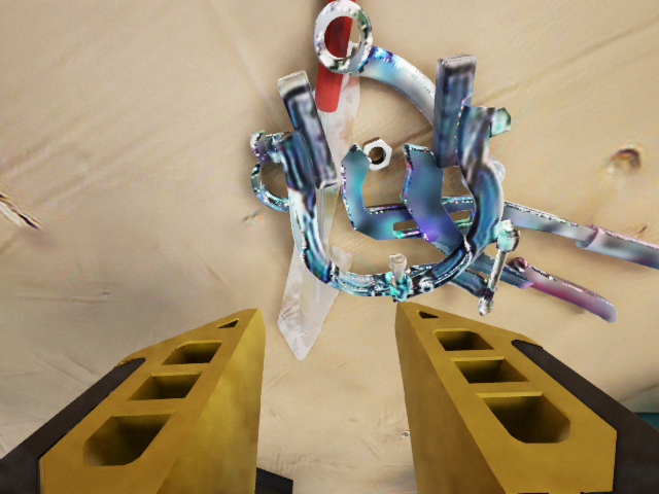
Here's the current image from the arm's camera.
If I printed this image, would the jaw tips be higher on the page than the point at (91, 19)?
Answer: no
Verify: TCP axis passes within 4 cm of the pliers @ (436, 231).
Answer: no
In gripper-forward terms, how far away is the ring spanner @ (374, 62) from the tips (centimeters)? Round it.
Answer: 7
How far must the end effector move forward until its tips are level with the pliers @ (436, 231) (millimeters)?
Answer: 65
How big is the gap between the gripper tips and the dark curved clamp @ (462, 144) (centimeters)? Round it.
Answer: 9
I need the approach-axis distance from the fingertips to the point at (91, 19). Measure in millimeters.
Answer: 81
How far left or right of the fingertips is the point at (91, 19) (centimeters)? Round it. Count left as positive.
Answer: 9
